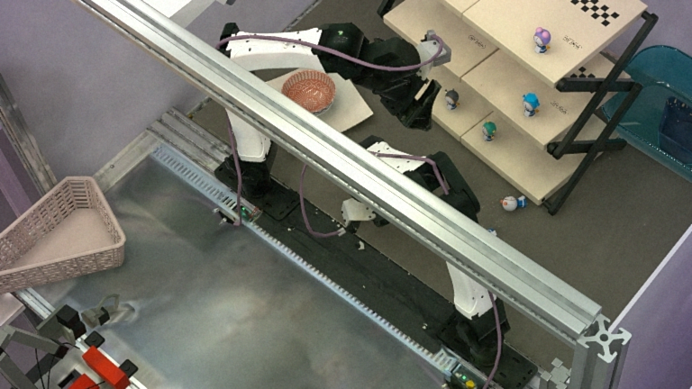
So how far is the blue toy at (530,104) from the pink basket at (81,247)?
[1] 0.97 metres [2] 1.87 metres
-> 1
What depth would a depth sensor at the camera report for the blue toy at (530,104)?
[1] 1.30 metres [2] 3.77 metres [3] 2.21 metres [4] 6.43 metres
-> 3
Give the depth of the surface at (41,280) relative to the camera.
[1] 2.37 metres [2] 1.13 metres [3] 0.26 metres [4] 0.54 metres
-> 1
